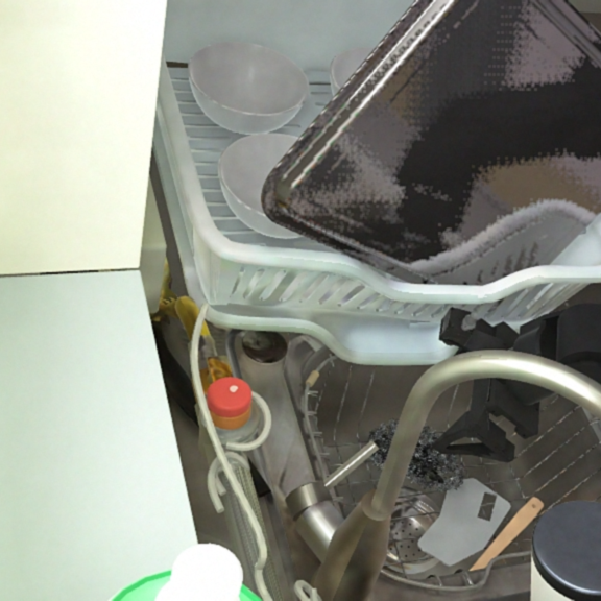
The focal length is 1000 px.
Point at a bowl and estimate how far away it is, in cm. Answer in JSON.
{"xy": [256, 100], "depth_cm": 119.7}
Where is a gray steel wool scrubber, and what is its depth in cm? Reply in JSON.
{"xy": [422, 458], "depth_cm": 105.5}
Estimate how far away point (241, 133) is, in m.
1.135
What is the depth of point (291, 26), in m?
1.256
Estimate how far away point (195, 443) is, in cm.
88.9
